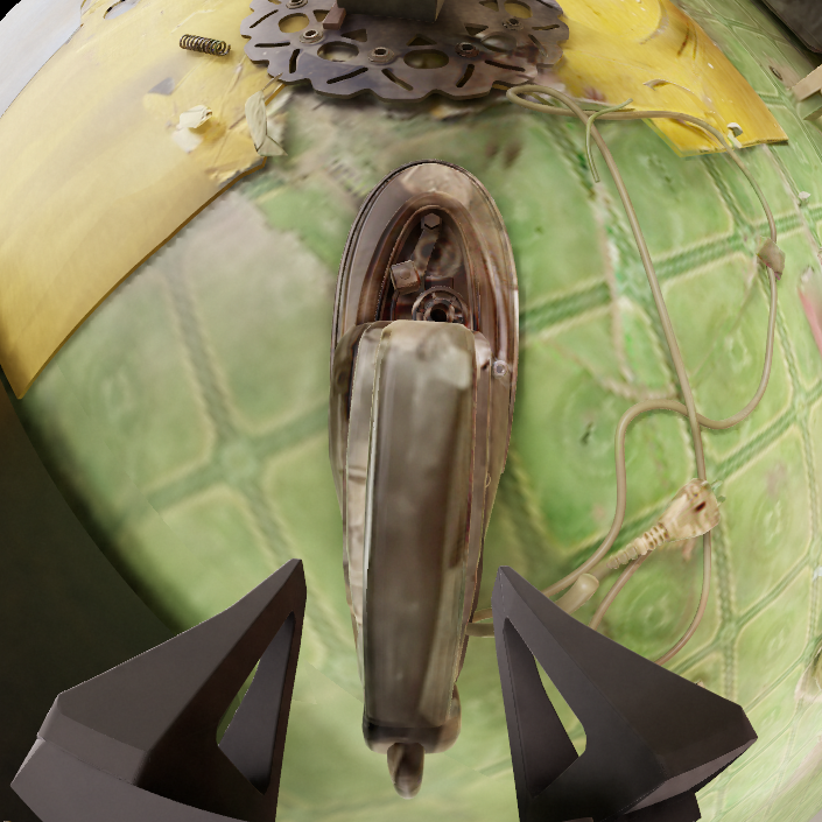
[INFO] Up or down in image to aim the fingers at the rusty clothes iron: up
[INFO] in-plane offset from the tool axis to the rusty metal contraption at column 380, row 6: left 0.7 inches, up 12.0 inches
[INFO] the brown power cord at column 696, row 513 lateral displacement from the fingertips: right 6.9 inches
[INFO] point column 356, row 564 fingertip range: 2.8 inches
[INFO] sideways and up-down TCP shift to point column 362, row 300: left 0.8 inches, up 2.5 inches
[INFO] axial distance tip to the rusty clothes iron: 0.5 inches
